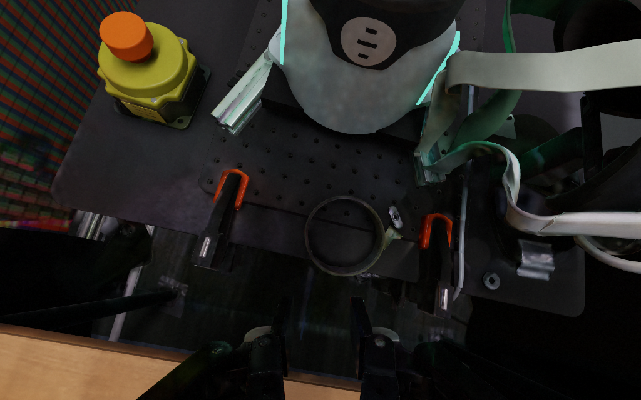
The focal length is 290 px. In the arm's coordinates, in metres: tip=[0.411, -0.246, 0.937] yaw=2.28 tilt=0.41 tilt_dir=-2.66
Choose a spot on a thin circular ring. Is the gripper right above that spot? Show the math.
Thin circular ring: at (364, 265)
Where the gripper would land: (295, 275)
Gap right in the picture ≈ 0.057 m
Gap up in the picture ≈ 0.028 m
Picture right, in the arm's axes = (cos(yaw), sin(yaw)) = (cos(2.28), sin(2.28)) = (-0.651, 0.759)
Picture up, in the arm's axes = (-sin(yaw), cos(yaw)) = (-0.759, -0.651)
Move = gap right × picture right + gap up × picture up = 0.057 × (-0.651, 0.759) + 0.028 × (-0.759, -0.651) = (-0.058, 0.025) m
Target = tip + move = (0.411, -0.246) + (-0.058, 0.025) = (0.353, -0.221) m
Distance to move = √((-0.058)² + 0.025²) = 0.063 m
Lined up (within 0.02 m)? 0.063 ≥ 0.02, so no
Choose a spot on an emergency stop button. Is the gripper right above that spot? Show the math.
Emergency stop button: at (160, 91)
Where the gripper would land: (295, 275)
Gap right in the picture ≈ -0.152 m
Gap up in the picture ≈ 0.195 m
Picture right, in the arm's axes = (cos(yaw), sin(yaw)) = (cos(2.28), sin(2.28)) = (-0.651, 0.759)
Picture up, in the arm's axes = (-sin(yaw), cos(yaw)) = (-0.759, -0.651)
Move = gap right × picture right + gap up × picture up = -0.152 × (-0.651, 0.759) + 0.195 × (-0.759, -0.651) = (-0.049, -0.242) m
Target = tip + move = (0.411, -0.246) + (-0.049, -0.242) = (0.362, -0.488) m
Distance to move = √((-0.049)² + (-0.242)²) = 0.247 m
Lined up (within 0.02 m)? 0.247 ≥ 0.02, so no
